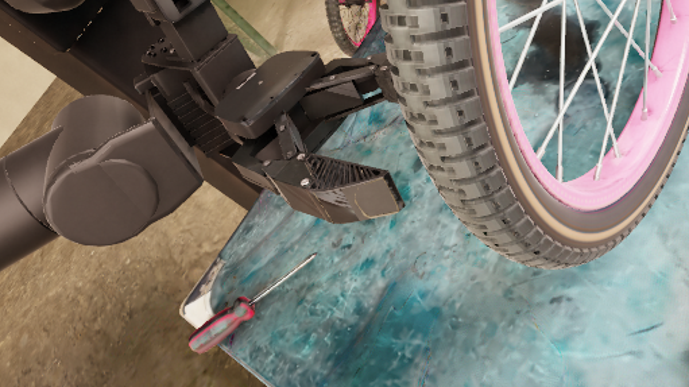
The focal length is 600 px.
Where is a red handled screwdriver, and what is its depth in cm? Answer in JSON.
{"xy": [213, 325], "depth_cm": 64.6}
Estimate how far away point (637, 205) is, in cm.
42.0
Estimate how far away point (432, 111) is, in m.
0.252
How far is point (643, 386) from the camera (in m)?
0.402
